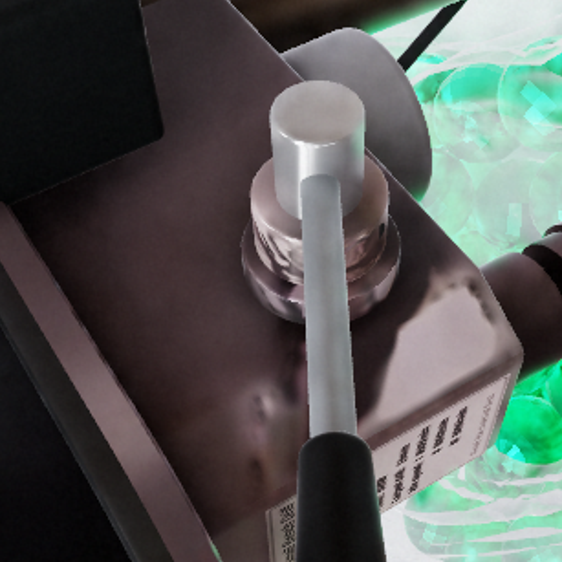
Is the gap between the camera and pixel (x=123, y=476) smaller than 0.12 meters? no
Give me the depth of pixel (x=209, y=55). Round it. 0.26 meters
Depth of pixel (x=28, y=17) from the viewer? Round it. 0.19 meters
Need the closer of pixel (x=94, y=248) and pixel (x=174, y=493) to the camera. pixel (x=174, y=493)
